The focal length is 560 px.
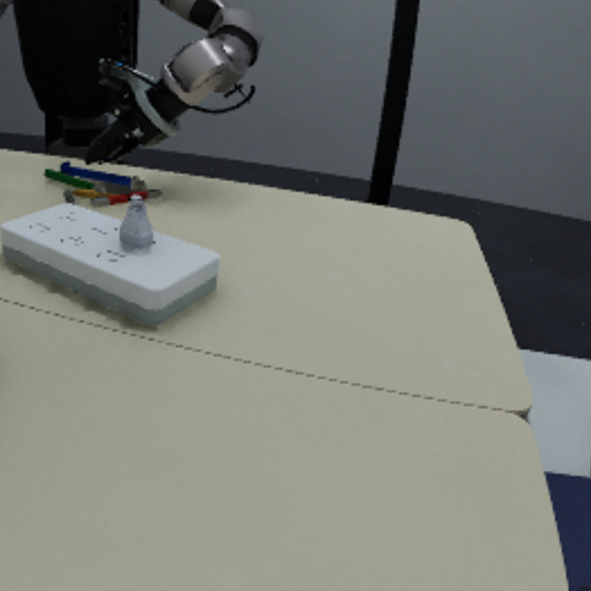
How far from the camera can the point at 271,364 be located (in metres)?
0.36

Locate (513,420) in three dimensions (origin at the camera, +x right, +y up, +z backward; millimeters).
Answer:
(142, -81, -337)

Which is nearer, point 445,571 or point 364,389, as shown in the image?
point 445,571

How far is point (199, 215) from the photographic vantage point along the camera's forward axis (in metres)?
0.59

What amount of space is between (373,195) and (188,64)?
1.06 meters

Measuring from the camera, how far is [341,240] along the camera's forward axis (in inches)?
22.70

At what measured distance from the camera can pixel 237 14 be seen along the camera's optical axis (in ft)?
2.26

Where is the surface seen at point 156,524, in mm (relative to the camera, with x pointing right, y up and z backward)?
(-58, -104, -231)

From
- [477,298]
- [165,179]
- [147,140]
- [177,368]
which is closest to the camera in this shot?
[177,368]

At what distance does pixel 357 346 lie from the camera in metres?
0.40

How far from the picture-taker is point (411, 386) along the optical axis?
1.177 feet

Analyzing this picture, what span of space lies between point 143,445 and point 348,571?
0.12 m

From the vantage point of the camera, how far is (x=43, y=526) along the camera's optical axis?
8.42 inches

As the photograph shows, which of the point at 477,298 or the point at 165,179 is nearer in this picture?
the point at 477,298

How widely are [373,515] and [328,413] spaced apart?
3.10 inches

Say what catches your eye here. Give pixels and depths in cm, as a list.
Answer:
- white power strip [93, 240]: 41.9 cm

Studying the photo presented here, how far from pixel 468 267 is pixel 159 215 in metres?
0.33

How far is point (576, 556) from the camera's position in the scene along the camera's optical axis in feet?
1.04
